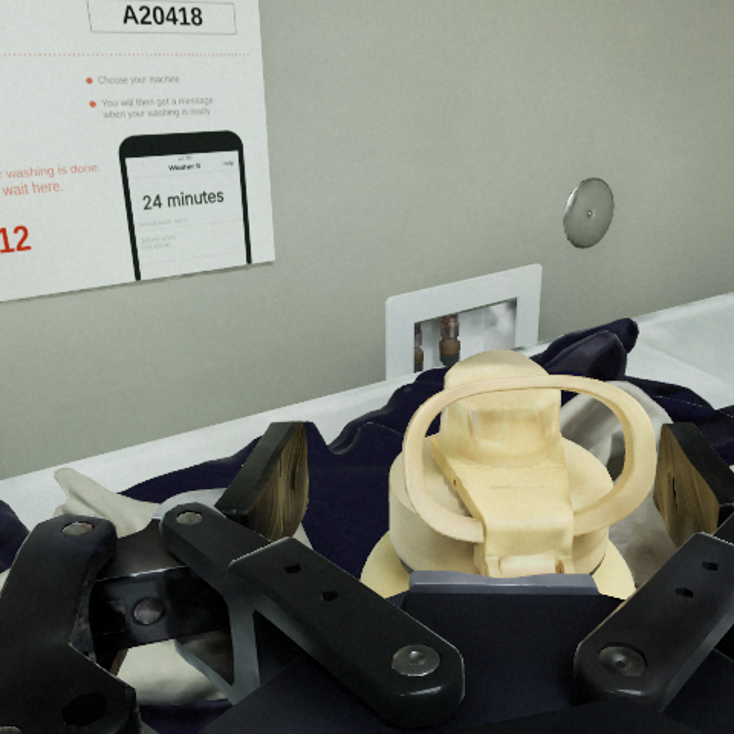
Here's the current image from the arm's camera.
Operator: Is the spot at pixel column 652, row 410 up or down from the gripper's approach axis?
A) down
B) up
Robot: A
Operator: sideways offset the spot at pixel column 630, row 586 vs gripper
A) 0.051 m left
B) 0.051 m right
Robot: B
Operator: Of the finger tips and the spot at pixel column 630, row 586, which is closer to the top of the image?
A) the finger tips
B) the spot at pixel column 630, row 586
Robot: A
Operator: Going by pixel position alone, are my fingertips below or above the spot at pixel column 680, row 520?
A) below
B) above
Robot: B
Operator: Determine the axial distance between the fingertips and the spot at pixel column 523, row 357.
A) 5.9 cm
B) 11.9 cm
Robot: A
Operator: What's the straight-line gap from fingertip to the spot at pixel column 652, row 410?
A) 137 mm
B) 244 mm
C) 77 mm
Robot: B
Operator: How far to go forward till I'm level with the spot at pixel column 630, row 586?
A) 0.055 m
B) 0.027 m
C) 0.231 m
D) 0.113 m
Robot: B
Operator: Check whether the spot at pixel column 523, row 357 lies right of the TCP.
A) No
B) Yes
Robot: B
